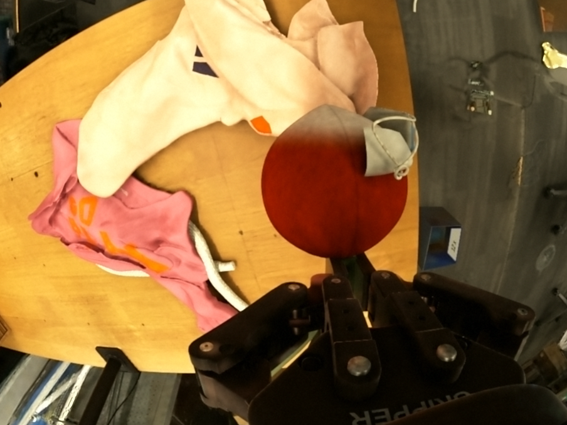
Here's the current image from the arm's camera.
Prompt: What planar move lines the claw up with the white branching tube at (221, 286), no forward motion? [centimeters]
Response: left by 11.9; down by 11.5

